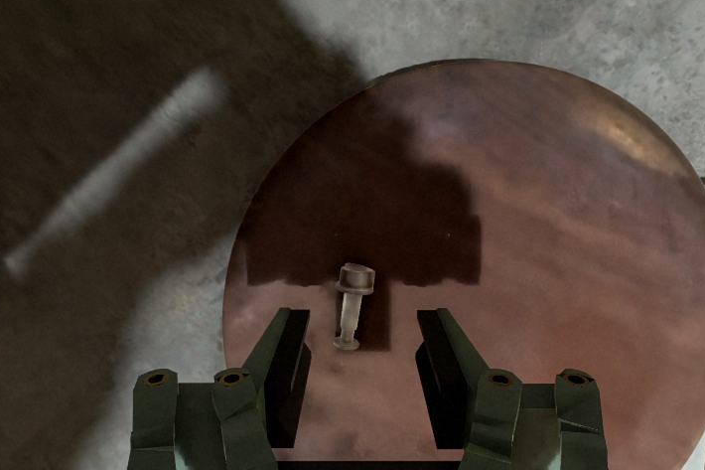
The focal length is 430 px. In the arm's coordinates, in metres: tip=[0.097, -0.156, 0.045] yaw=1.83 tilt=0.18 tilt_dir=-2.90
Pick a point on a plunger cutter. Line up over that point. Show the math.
Plunger cutter: at (352, 276)
Where the gripper would land: (361, 299)
Error right in the image ≈ -0.005 m
Error up in the image ≈ 0.016 m
Image right, in the arm's axes = (cos(yaw), sin(yaw)) = (cos(1.83), sin(1.83)) = (-0.256, 0.967)
Image up, in the arm's axes = (-sin(yaw), cos(yaw)) = (-0.967, -0.256)
Move = error right × image right + error up × image up = -0.005 × (-0.256, 0.967) + 0.016 × (-0.967, -0.256) = (-0.014, -0.009) m
Goal = tip + move = (0.097, -0.156) + (-0.014, -0.009) = (0.083, -0.165) m
Length of the move = √((-0.014)² + (-0.009)²) = 0.017 m
Lined up already (within 0.02 m)? 0.017 < 0.02, so yes
